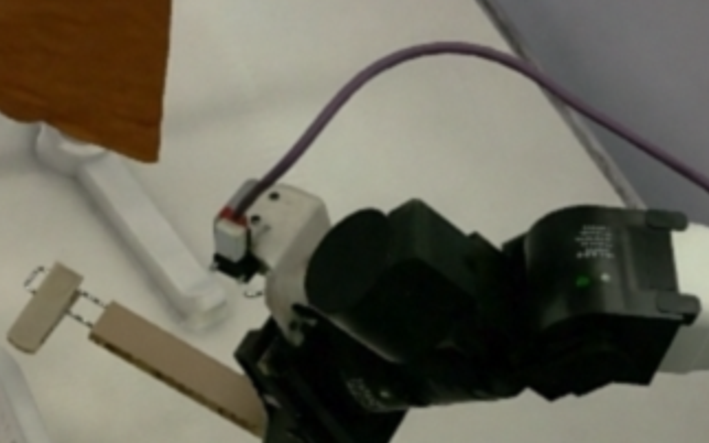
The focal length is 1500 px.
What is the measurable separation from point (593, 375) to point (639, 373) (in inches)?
1.30

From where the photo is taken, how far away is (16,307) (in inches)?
43.39

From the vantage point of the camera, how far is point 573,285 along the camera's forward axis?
0.701 m

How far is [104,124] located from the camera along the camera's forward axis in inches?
37.79

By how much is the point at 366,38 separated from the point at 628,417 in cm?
43.1

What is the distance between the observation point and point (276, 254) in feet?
2.551

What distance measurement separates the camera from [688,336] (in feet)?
2.317

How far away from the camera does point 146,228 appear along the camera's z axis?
3.784ft

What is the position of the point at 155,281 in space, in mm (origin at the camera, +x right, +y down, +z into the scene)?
(-153, 46, 1146)

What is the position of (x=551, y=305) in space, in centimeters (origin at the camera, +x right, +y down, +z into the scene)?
(9.3, 3.9, 70.2)

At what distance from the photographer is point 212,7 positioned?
4.448ft

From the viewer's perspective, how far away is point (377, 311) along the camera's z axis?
0.701 metres

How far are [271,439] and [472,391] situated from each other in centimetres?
18.5
